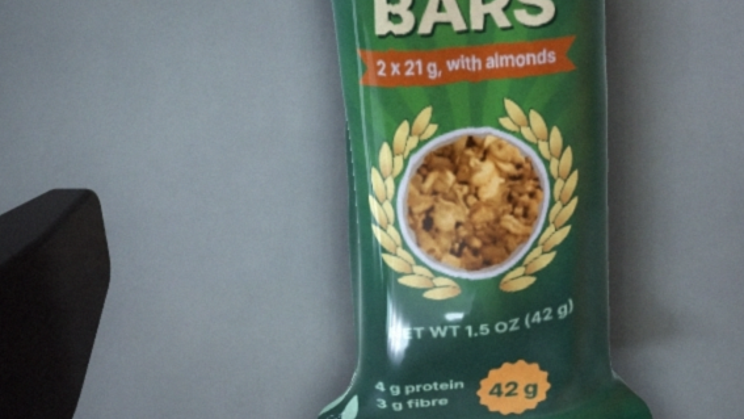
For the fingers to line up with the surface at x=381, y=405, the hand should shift 1.0 centimeters to the left.
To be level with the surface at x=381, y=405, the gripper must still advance 4.7 centimeters.
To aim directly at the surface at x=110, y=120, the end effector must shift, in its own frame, down.
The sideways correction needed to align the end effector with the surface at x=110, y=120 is 5.4 centimeters to the left.
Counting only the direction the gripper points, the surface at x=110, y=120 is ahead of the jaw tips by 7.2 centimeters.
